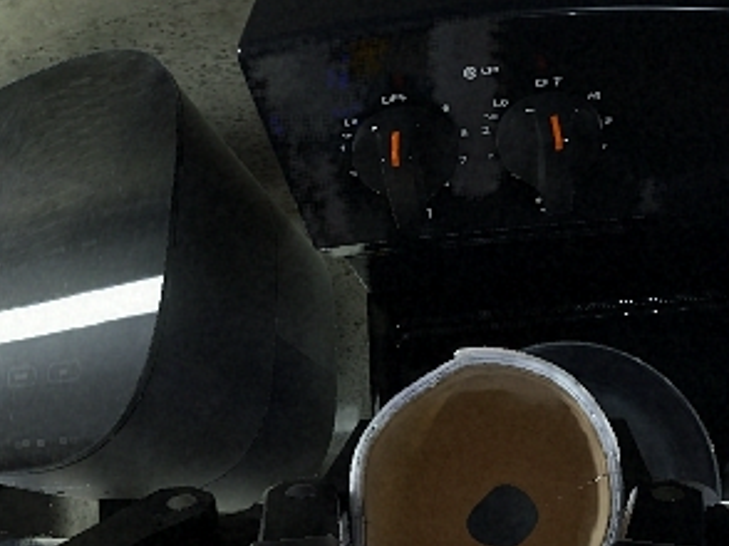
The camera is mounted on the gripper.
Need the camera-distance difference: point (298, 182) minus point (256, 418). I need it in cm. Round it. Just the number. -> -6
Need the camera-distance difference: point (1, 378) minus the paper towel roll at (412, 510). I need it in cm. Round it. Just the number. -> 17
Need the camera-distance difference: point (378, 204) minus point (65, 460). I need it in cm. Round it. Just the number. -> 7
